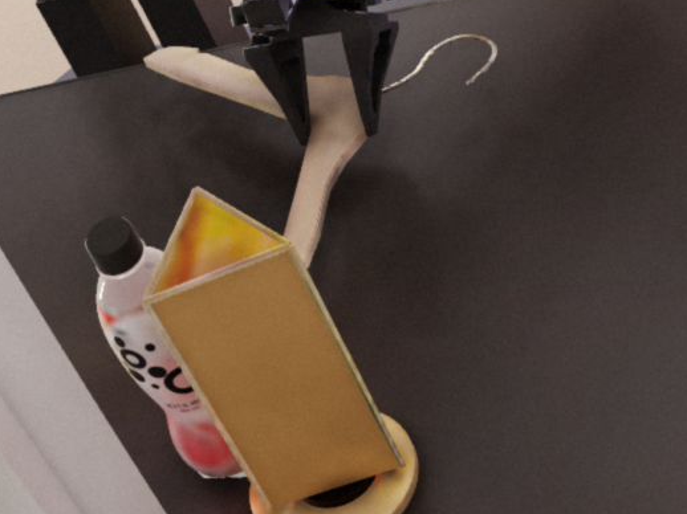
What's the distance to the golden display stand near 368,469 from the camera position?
Depth: 1.36 meters.
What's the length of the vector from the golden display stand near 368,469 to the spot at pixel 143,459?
It comes to 0.18 meters.
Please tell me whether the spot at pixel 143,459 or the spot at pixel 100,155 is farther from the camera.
Looks like the spot at pixel 100,155.
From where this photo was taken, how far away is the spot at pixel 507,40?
Maybe 1.63 meters.
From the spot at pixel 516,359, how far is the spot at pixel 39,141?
Close to 0.48 meters.
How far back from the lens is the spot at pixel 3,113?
I'd say 1.77 meters.
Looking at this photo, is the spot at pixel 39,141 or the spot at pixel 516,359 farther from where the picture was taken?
The more distant is the spot at pixel 39,141.
